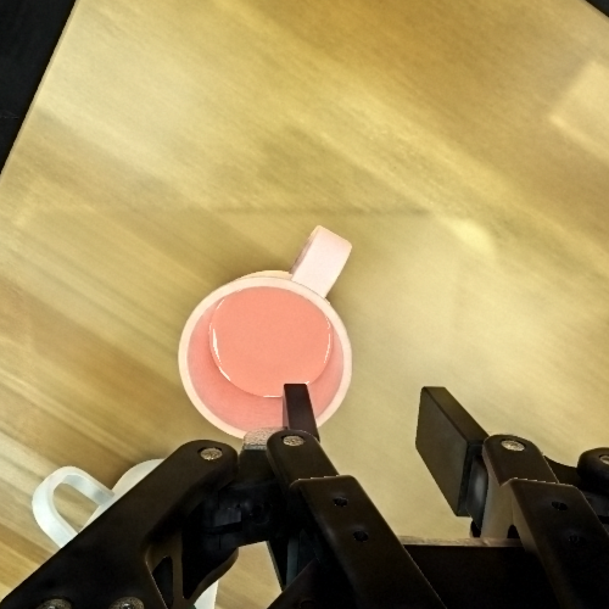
* **gripper advance to level with the pink cup at (x=272, y=337) (centimetres):** 5.8
* **left or right from the gripper to the pink cup at (x=272, y=337):** left
* **end effector lateral offset to the spot at (x=76, y=52) (centimetres; use signs: + is left):** +11.3
* **Hand cam up/down from the gripper's centerline for the spot at (x=352, y=430):** down
* **fingers-to-pink cup at (x=272, y=337) vertical offset, tool frame (centimetres; use signs: + is up):** +0.7
* **tool tip to the spot at (x=269, y=132) (centimetres):** 13.3
* **tool tip to the spot at (x=76, y=52) along axis (centimetres):** 10.1
